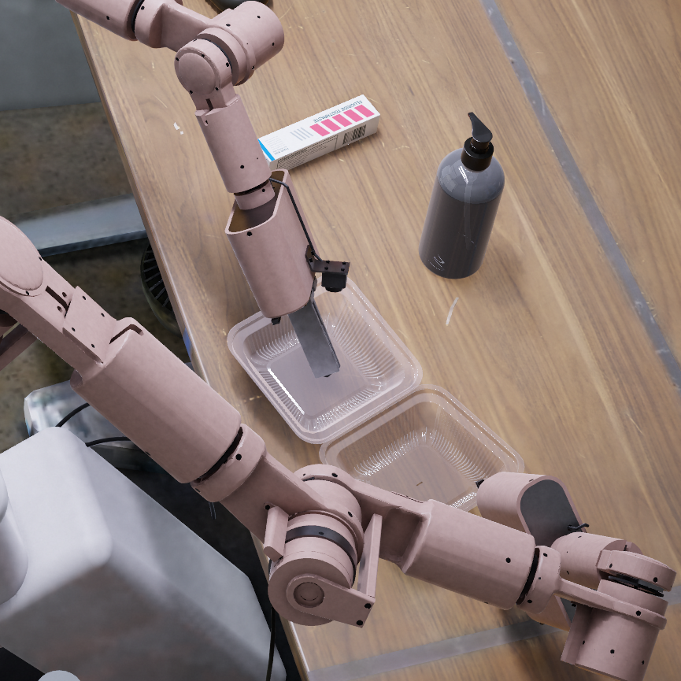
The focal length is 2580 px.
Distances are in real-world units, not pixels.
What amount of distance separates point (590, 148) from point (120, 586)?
0.746 metres

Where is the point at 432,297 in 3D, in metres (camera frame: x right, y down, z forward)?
(0.096, -0.044, 2.680)

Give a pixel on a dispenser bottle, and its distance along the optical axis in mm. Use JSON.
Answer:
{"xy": [444, 227], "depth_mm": 2635}

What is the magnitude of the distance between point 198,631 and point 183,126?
70.5cm

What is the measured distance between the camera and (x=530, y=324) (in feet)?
8.778

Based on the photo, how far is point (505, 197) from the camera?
2.776m

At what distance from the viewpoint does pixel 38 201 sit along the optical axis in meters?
3.813

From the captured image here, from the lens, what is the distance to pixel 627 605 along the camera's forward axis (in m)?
2.132

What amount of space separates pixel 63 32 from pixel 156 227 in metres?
1.183

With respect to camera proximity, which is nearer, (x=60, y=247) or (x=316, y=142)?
(x=316, y=142)

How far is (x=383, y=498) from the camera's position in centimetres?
211.6

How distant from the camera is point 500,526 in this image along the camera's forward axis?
2138 mm

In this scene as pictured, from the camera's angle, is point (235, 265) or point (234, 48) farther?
point (235, 265)

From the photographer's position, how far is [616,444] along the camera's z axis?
259.8 centimetres

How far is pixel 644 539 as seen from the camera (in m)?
2.533

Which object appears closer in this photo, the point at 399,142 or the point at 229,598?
the point at 399,142

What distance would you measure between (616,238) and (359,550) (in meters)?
0.792

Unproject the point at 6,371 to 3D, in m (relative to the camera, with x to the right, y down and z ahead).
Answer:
(-0.468, 0.043, 3.623)
